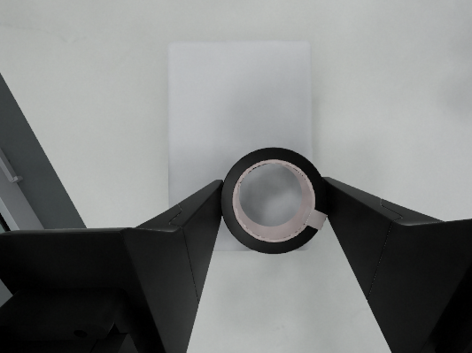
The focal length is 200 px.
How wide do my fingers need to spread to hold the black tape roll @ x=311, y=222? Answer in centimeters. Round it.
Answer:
5 centimeters.
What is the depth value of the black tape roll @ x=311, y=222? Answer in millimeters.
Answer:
98 millimeters.
